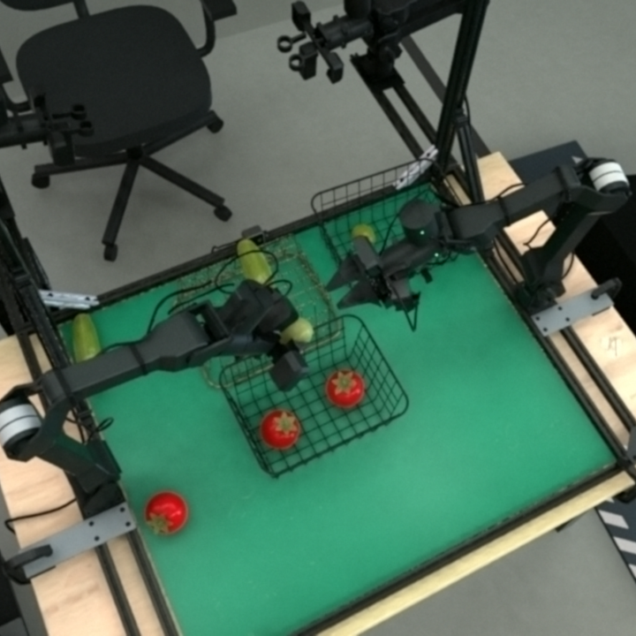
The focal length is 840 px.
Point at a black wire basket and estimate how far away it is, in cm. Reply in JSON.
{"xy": [332, 447], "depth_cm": 142.3}
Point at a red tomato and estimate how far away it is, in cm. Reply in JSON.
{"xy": [164, 505], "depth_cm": 140.8}
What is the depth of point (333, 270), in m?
1.73
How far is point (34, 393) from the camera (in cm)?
111.1
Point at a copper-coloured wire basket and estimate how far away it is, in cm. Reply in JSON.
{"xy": [307, 269], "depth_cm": 172.4}
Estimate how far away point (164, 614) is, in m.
1.38
